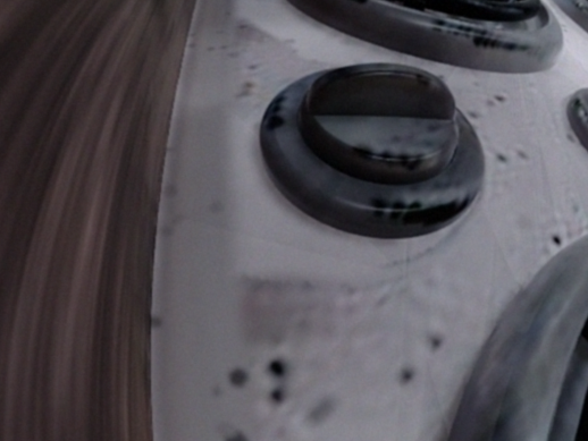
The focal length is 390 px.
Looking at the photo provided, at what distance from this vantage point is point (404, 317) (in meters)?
0.063

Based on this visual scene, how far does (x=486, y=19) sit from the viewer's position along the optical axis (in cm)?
10.7

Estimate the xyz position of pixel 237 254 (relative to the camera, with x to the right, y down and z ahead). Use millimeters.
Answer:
(-10, 6, 69)

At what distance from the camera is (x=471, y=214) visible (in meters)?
0.075

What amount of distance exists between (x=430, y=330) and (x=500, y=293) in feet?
0.055

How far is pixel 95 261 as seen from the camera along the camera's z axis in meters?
0.042

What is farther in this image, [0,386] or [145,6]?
[145,6]

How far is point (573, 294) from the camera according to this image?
52 millimetres

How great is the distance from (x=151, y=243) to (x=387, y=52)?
90 millimetres

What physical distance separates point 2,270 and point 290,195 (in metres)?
0.056

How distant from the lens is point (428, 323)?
0.203 ft

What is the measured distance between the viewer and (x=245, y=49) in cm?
10.9

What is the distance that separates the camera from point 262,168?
8.1 cm

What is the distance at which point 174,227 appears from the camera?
0.072 metres

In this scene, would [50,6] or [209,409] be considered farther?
[209,409]

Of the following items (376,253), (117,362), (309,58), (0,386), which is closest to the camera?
(0,386)

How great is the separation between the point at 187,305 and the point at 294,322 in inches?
0.71

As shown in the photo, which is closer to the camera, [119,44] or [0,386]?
[0,386]

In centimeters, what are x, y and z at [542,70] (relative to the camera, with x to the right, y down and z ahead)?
(9.0, -5.4, 11.3)

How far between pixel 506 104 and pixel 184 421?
0.113 meters

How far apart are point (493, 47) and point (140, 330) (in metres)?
0.122

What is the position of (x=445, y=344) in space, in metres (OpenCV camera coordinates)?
(0.025, 0.021, 0.060)

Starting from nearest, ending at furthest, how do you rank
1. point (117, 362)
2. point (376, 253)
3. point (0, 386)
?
point (0, 386) → point (117, 362) → point (376, 253)
